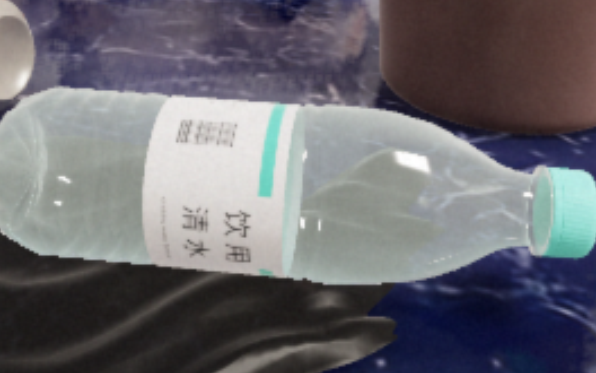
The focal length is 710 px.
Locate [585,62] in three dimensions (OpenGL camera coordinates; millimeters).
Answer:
(152, 65, -369)

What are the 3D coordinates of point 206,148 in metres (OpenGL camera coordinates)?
(-0.030, 0.013, -0.235)

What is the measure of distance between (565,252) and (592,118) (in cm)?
17.7

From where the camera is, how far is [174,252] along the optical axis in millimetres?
245

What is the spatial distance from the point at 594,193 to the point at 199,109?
138 millimetres

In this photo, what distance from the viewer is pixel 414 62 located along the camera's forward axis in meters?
0.405

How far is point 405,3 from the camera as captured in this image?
0.393 meters

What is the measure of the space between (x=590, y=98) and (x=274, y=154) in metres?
0.230

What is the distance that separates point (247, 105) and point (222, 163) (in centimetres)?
2.9

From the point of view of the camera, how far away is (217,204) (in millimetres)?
233

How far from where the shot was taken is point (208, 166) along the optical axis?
0.234 metres

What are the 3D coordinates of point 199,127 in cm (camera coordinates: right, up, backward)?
(-3.3, 2.0, -24.0)

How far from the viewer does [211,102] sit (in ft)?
0.827

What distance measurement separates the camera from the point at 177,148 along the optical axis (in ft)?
0.775

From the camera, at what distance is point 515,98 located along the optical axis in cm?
38.1

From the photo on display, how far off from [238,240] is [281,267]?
0.061 ft

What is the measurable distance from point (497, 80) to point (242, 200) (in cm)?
20.2

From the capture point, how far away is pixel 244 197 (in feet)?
0.761
